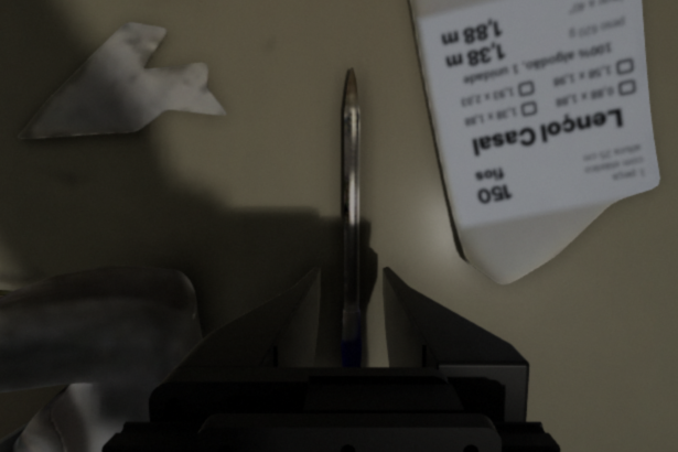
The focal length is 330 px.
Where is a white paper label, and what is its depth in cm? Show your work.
Pixel: (578, 100)
Edges: (434, 132), (650, 110)
Span in pixels = sqrt((650 - 434)**2 + (132 - 110)**2) = 217 px
Actual span ~ 9.7 cm
Distance from the camera = focal length * actual span / span in pixels = 330 * 9.7 / 217 = 14.8 cm
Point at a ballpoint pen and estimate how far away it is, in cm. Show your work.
Pixel: (348, 174)
Edges: (352, 67), (352, 312)
Span in pixels = 312 - 67 = 245 px
Actual span ~ 11.1 cm
Distance from the camera = focal length * actual span / span in pixels = 330 * 11.1 / 245 = 15.0 cm
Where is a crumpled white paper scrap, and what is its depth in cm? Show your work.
Pixel: (114, 79)
Edges: (106, 40), (123, 133)
Span in pixels = sqrt((123 - 106)**2 + (133 - 40)**2) = 95 px
Actual span ~ 4.0 cm
Distance from the camera = focal length * actual span / span in pixels = 330 * 4.0 / 95 = 13.9 cm
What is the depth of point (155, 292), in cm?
13.0
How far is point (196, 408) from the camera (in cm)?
6.5
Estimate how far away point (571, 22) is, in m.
0.14
